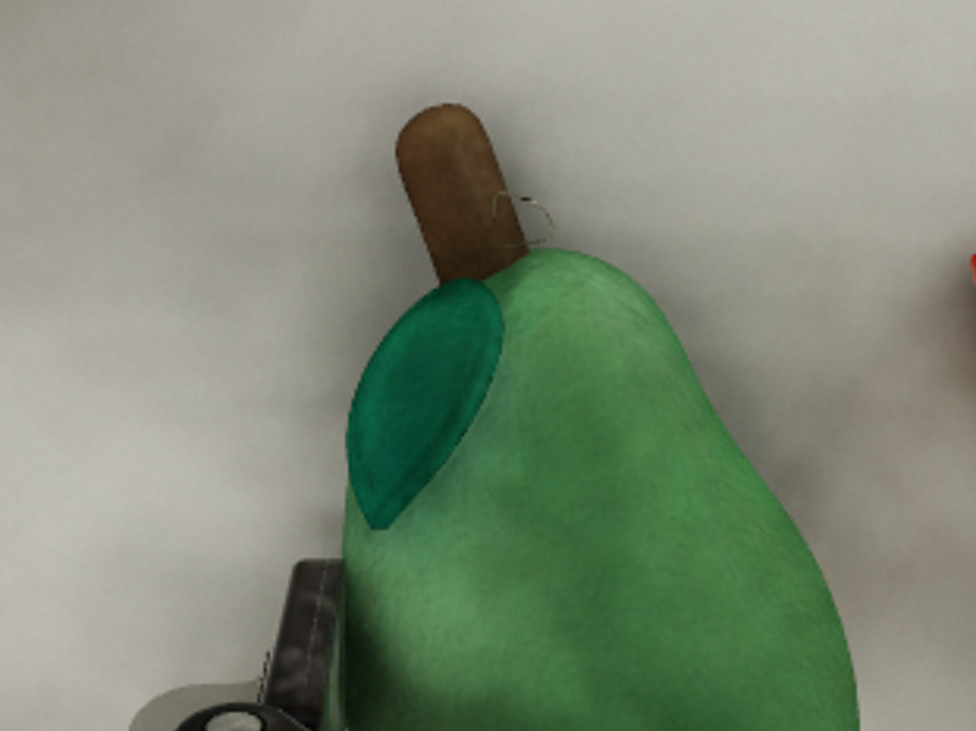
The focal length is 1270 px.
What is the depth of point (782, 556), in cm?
14.6
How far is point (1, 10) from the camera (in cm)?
14.7
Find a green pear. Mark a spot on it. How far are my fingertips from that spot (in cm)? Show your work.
Where the fingertips would meet: pixel (656, 589), depth ≈ 17.1 cm
Green pear: pixel (528, 685), depth ≈ 13.9 cm
Forward = object depth - fingertip depth = 13.9 - 17.1 = -3.2 cm
Right of the fingertips ≈ -1.9 cm
Down from the fingertips ≈ 0.9 cm
Distance = sqrt(forward^2 + right^2 + down^2) = sqrt((-3.2)^2 + (-1.9)^2 + 0.9^2) = 3.8 cm
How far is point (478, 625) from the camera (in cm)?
14.1
